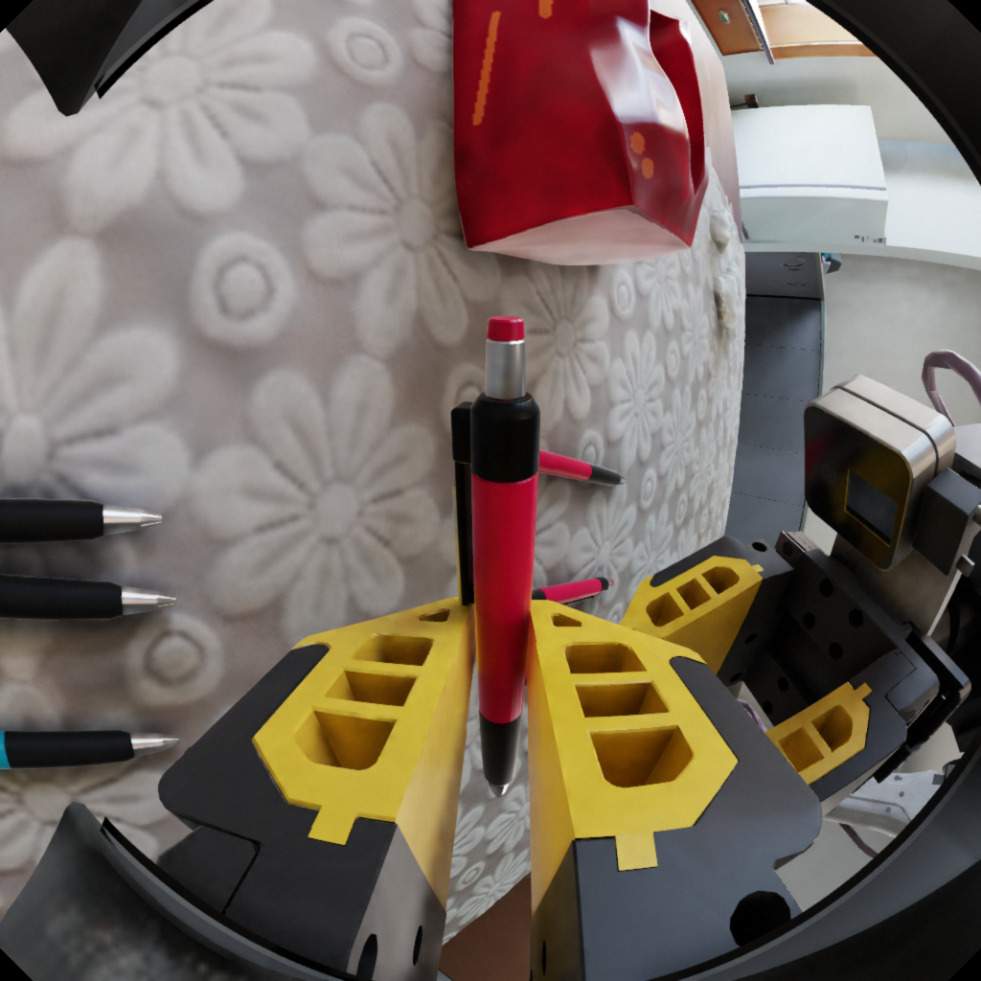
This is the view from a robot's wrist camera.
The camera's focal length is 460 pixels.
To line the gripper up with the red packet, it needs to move 2.3 cm right.
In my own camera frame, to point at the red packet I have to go up.
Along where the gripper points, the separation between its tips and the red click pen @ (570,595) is 11.8 cm.
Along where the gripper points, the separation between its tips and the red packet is 7.8 cm.
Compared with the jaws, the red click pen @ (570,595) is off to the right.
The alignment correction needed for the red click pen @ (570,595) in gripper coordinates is 3.6 cm right and 10.0 cm down.
